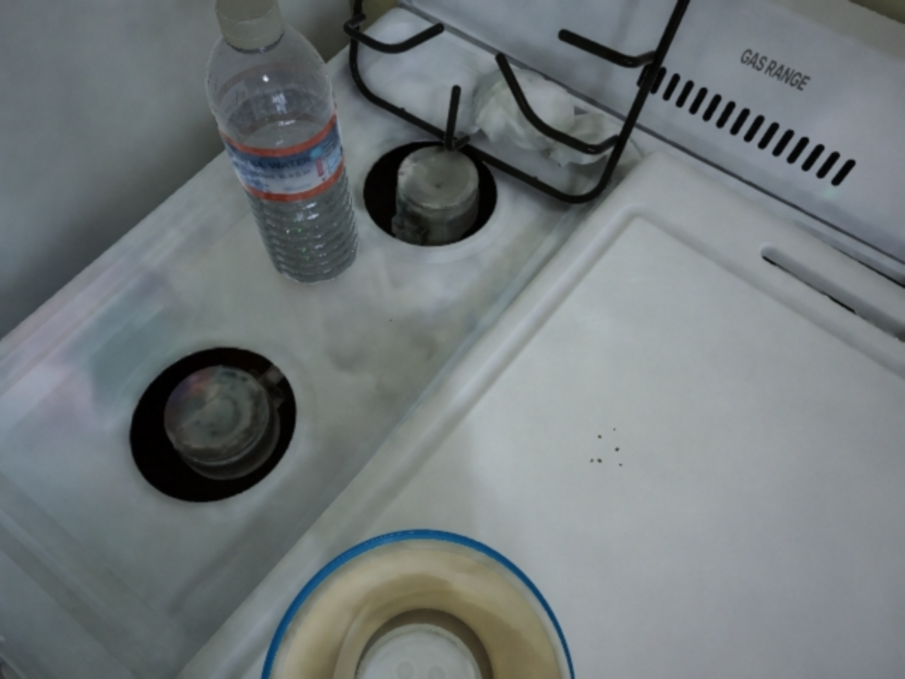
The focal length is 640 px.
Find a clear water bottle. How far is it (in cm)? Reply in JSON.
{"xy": [279, 101], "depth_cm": 30.4}
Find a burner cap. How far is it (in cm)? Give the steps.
Location: (218, 396)
Edges: (179, 452), (254, 377)
Size in pixels = √((254 − 179)² + (452 − 377)²) = 106 px
True size ≈ 6.1 cm
Distance = focal length × true size ÷ size in pixels = 640 × 6.1 ÷ 106 = 36.8 cm
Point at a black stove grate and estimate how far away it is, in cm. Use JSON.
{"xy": [614, 57], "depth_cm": 37.1}
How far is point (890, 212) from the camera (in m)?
0.427
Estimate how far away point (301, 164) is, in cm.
33.8
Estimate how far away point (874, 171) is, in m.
0.420
